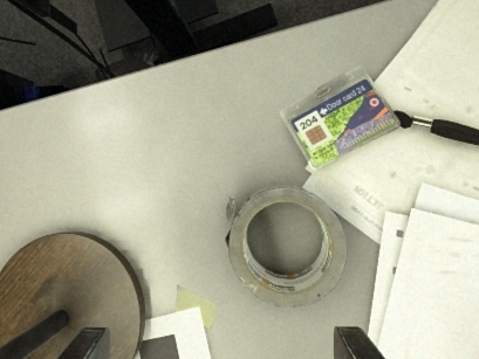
how much further does the gripper need to advance to be level with the black lanyard ribbon at pixel (464, 138)
Answer: 0.227 m
how much further does the gripper need to advance to be level with the paper sheet at pixel (384, 277)
Answer: 0.237 m
how much further does the gripper need to advance to be level with the spot at (59, 129)
Answer: 0.295 m
how much further does the gripper need to advance to be level with the spot at (450, 198)
Answer: 0.232 m
How do I reposition the tool tip sideways and up or down so it's aimed at the black lanyard ribbon at pixel (464, 138)?
Answer: right: 0.229 m, up: 0.069 m
Gripper needs to go left or right to reach the paper sheet at pixel (384, 277)?
Answer: right
wrist cam says up or down from the tool axis for the spot at (59, 129)?
Answer: up
